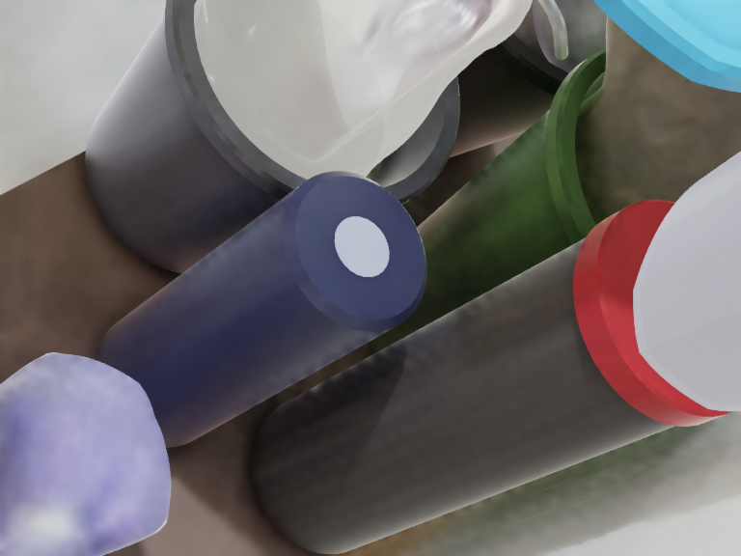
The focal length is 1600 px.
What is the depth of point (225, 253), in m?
0.72
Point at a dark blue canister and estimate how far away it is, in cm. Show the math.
Pixel: (242, 327)
Opposite edges: (220, 245), (315, 371)
Size in the image = sqrt((315 - 220)**2 + (371 - 245)**2) = 158 px
Actual size ~ 7.2 cm
Depth = focal length * actual size / size in the image = 1600 * 7.2 / 158 = 72.9 cm
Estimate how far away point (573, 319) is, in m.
0.64
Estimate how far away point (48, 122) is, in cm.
108.4
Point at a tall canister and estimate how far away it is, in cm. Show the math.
Pixel: (506, 424)
Opposite edges: (452, 310), (515, 487)
Size in the image = sqrt((515 - 452)**2 + (487 - 310)**2) = 188 px
Actual size ~ 8.6 cm
Depth = focal length * actual size / size in the image = 1600 * 8.6 / 188 = 73.2 cm
